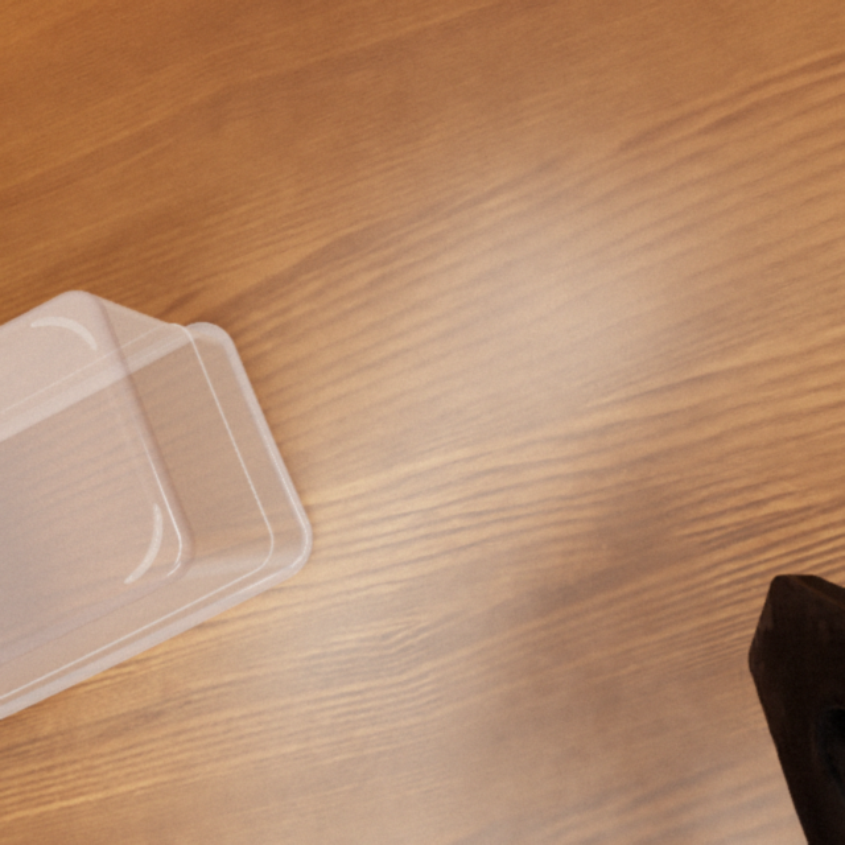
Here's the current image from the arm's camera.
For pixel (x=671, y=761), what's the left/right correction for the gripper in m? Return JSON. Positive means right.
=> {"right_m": 0.112}
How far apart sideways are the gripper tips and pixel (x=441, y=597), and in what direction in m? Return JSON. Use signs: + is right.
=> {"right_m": 0.015}
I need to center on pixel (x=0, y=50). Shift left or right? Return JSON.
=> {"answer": "left"}
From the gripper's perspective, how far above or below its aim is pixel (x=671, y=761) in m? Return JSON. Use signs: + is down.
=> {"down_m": 0.198}
